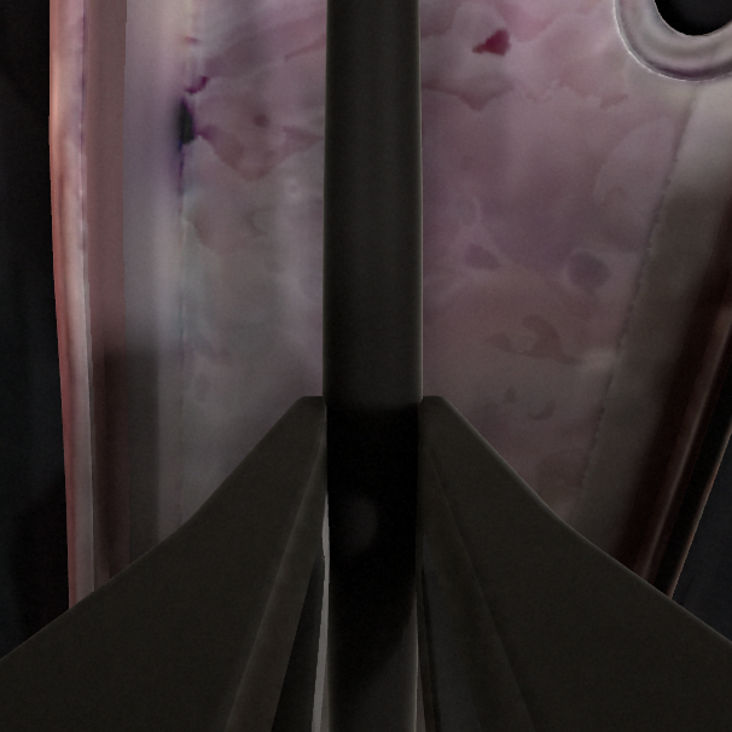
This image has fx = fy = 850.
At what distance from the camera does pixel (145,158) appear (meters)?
0.100 meters
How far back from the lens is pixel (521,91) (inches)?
3.8 inches
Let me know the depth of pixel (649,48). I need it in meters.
0.094 meters
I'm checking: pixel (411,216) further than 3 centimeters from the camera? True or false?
true
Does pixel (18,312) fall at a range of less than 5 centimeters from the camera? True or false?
false
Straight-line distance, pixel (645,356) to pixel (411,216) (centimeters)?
4.7 centimeters
